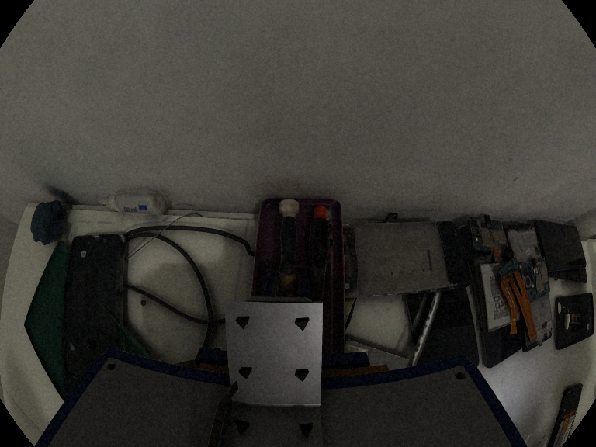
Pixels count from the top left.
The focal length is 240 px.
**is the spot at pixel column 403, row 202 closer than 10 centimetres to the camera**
nope

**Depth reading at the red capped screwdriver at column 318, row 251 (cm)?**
about 18.4 centimetres

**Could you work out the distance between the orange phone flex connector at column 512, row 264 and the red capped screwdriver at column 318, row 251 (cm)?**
about 22.7 centimetres

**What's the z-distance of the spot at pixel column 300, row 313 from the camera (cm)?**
about 6.1 centimetres

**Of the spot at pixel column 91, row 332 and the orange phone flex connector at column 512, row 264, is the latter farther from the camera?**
yep

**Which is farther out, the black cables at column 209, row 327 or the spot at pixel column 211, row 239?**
the spot at pixel column 211, row 239

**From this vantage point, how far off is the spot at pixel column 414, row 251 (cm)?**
about 20.3 centimetres

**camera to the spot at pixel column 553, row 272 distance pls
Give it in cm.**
about 18.7 centimetres

